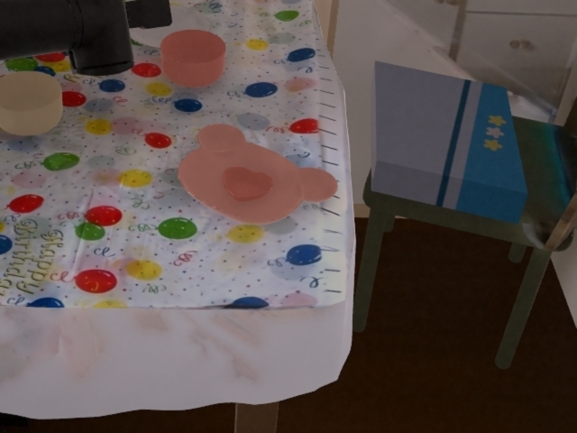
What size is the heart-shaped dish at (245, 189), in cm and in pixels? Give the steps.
True span ≈ 7.4 cm
Edges: (221, 178), (268, 192)
Span in pixels = √((268 − 221)² + (192 − 178)²) = 49 px
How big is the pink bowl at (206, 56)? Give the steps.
True span ≈ 10.4 cm
Edges: (161, 58), (225, 58)
Span in pixels = 225 − 161 = 64 px
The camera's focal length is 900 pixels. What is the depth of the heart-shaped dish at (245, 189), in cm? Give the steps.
Distance from the camera = focal length × true span / span in pixels = 900 × 7.4 / 49 = 135.9 cm
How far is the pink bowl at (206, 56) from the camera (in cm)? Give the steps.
Distance from the camera = focal length × true span / span in pixels = 900 × 10.4 / 64 = 146.2 cm
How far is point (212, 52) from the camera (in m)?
1.542
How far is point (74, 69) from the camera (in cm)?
119.7
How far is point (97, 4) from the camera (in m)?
1.134
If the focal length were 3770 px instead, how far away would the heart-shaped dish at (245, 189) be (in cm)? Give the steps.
Distance from the camera = focal length × true span / span in pixels = 3770 × 7.4 / 49 = 569.3 cm
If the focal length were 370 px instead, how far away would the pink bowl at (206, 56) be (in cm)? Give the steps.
Distance from the camera = focal length × true span / span in pixels = 370 × 10.4 / 64 = 60.1 cm
